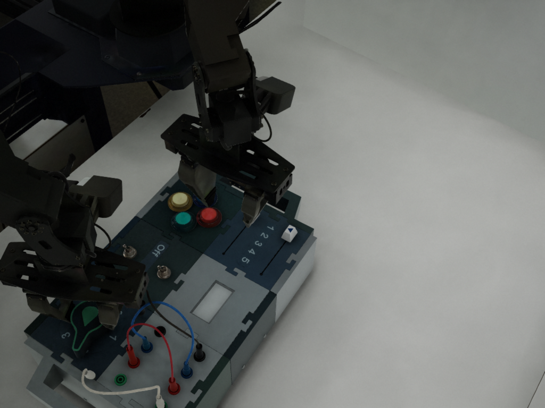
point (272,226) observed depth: 82.6 cm
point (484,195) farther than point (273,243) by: 16.2 cm
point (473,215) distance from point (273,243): 33.3 cm
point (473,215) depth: 94.7 cm
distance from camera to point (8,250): 65.8 cm
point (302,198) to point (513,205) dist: 32.3 cm
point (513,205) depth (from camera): 96.1 cm
